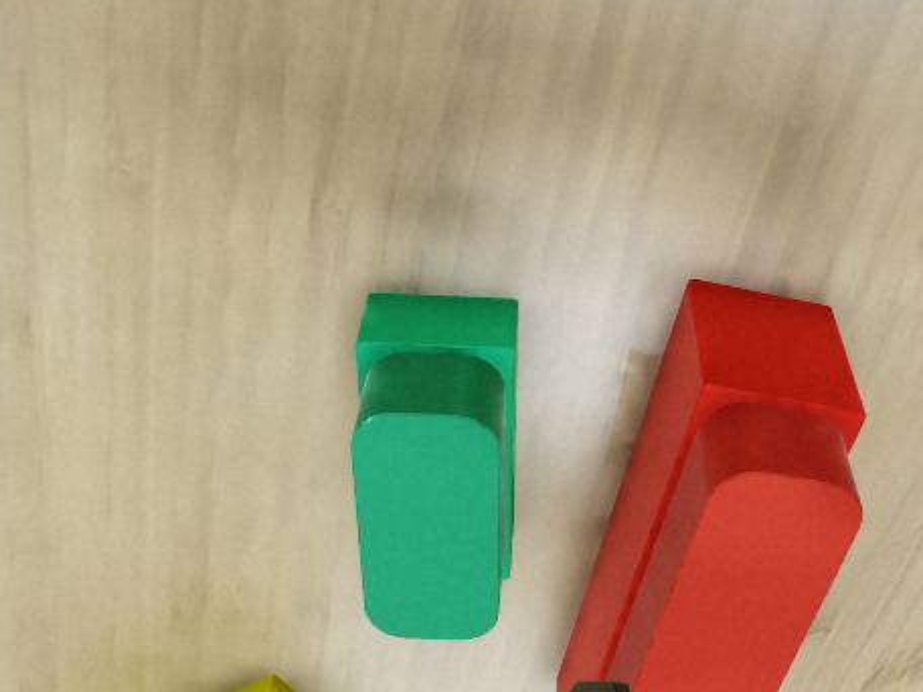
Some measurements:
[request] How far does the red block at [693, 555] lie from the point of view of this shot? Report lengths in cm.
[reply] About 21cm
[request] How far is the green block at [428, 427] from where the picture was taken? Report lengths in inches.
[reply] About 9in
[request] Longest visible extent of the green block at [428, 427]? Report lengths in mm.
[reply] About 72mm
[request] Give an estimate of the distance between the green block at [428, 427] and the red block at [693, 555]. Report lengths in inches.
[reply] About 2in
